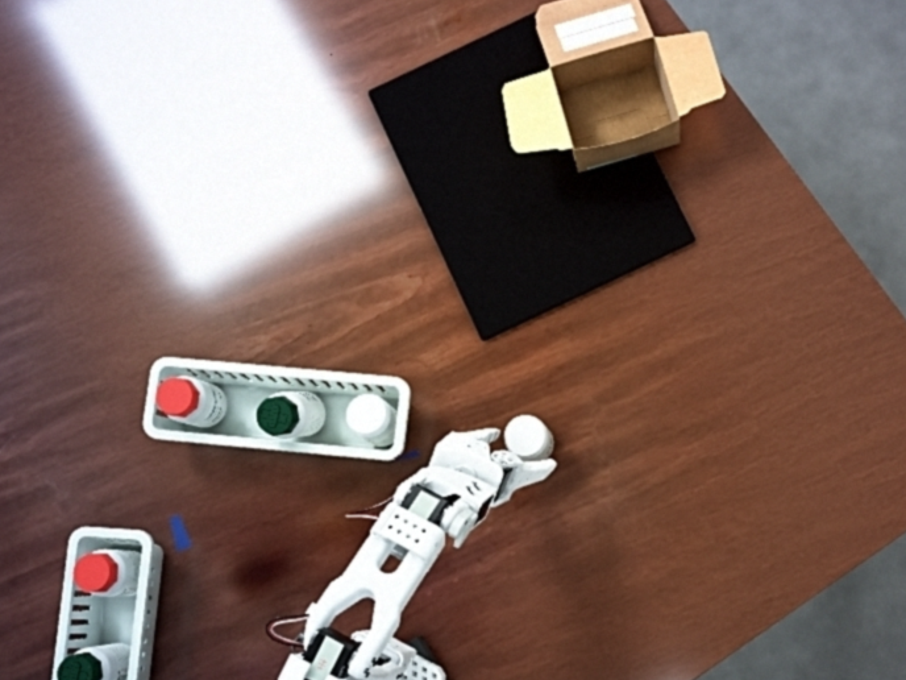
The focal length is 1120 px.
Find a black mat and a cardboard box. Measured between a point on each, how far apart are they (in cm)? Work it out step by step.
Black mat: pixel (540, 226), depth ~ 114.4 cm
Cardboard box: pixel (616, 71), depth ~ 114.8 cm
Gap across the image ~ 17.6 cm
Depth gap = 114.8 - 114.4 = 0.4 cm
Distance = sqrt(gap across the image**2 + depth gap**2) = sqrt(17.6**2 + 0.4**2) = 17.6 cm
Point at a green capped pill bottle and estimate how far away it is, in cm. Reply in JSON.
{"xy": [106, 662], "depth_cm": 105.8}
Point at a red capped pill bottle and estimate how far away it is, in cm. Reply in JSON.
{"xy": [202, 417], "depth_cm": 109.5}
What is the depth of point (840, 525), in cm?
109.7
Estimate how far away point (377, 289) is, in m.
1.152
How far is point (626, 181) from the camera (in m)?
1.144
